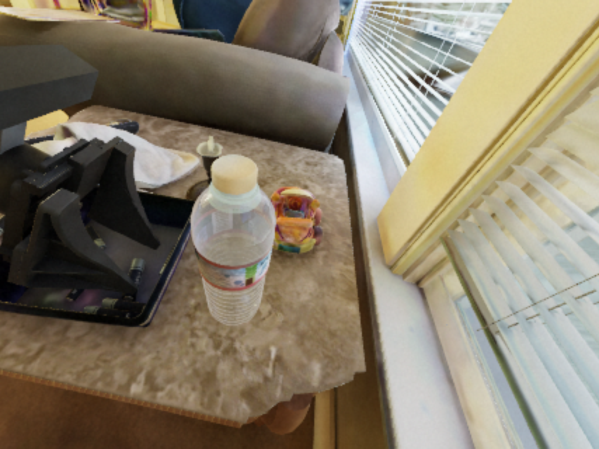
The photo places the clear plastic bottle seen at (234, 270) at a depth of 15.9 centimeters.
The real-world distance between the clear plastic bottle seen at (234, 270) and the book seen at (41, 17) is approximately 76.0 centimeters.
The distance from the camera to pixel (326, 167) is 53.0 centimeters.
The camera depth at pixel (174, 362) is 21.5 centimeters.
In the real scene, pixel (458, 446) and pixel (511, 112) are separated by 35.8 centimeters, point to point.
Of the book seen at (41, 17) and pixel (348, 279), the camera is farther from the book seen at (41, 17).
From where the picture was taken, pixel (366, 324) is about 51.1 centimeters away.
